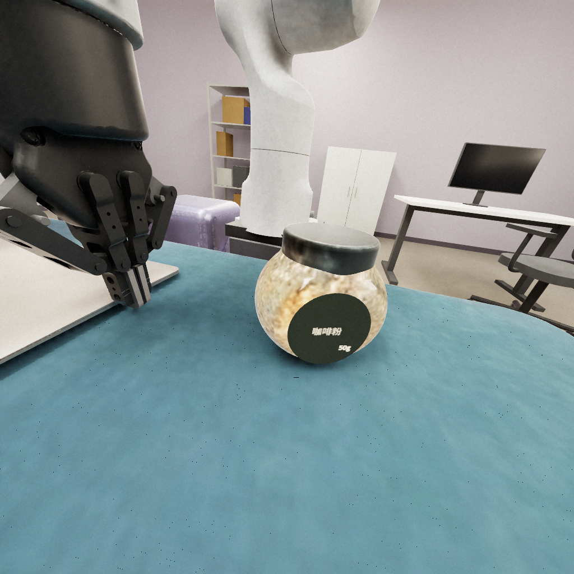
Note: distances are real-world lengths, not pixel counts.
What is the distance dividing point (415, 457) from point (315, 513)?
0.204 feet

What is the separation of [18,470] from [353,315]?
0.18 m

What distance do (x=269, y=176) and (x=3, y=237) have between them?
33.7 cm

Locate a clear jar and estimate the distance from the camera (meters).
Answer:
[327,322], 0.144 meters

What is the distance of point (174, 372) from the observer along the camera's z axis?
0.15m

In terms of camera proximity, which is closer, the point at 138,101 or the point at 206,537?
the point at 206,537

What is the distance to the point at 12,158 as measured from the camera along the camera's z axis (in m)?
0.12

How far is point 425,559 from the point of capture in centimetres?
8.8

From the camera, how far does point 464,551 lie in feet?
0.30

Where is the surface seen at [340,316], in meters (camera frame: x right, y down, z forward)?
(0.034, 0.019, 0.143)

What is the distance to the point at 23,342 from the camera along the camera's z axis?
146 mm

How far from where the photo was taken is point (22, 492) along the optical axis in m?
0.09

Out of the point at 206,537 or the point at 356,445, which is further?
the point at 356,445

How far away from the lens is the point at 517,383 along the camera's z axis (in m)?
0.17

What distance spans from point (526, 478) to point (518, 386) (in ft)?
0.27

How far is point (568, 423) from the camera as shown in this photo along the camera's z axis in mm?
148

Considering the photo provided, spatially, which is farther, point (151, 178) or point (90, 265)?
point (151, 178)

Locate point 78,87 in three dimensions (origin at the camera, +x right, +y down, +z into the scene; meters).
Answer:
(-0.099, -0.095, 0.106)
